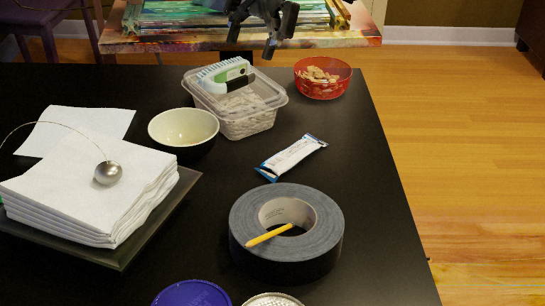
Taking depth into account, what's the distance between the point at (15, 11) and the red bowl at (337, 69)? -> 1577 mm
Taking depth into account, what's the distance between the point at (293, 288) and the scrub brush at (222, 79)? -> 427 mm
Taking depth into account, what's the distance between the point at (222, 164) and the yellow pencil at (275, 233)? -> 238 mm
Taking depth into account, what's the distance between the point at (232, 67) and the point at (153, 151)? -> 263 mm
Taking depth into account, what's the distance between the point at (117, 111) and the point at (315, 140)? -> 375 mm
